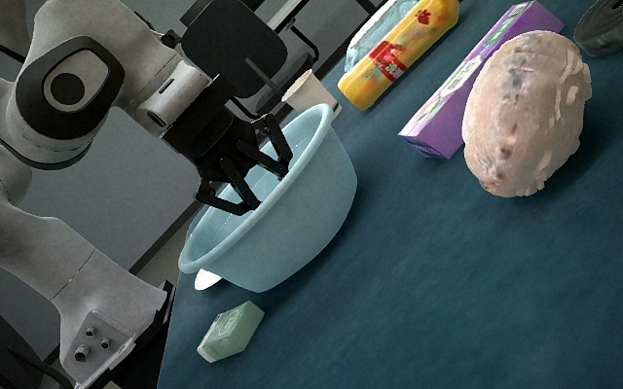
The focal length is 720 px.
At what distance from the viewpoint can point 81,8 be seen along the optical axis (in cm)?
74.3

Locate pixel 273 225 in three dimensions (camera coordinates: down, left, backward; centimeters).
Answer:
(3.2, 4.0, -75.4)

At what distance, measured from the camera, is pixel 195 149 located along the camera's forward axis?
0.796 m

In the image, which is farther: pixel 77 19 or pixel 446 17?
pixel 446 17

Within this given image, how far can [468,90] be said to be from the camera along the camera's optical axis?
699mm

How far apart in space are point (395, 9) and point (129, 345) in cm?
71.4

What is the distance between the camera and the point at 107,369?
114.2 centimetres

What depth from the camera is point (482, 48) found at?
2.400 feet

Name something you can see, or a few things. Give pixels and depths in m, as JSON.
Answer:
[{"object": "pink bath puff", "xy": [545, 73], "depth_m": 0.482}, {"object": "yellow bottle", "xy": [413, 41], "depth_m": 1.031}]

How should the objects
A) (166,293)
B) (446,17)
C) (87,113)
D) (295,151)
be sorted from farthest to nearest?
(166,293)
(446,17)
(295,151)
(87,113)

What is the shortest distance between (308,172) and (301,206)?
3.7 cm

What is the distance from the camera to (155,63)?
0.766 meters

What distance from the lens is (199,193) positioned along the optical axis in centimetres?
81.4

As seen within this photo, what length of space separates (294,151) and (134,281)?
41.3 centimetres

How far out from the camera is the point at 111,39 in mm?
749

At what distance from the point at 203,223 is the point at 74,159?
185 mm

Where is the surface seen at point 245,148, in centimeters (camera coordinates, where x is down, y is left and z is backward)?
(-5.3, 7.5, -82.0)

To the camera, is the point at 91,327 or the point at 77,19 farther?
the point at 91,327
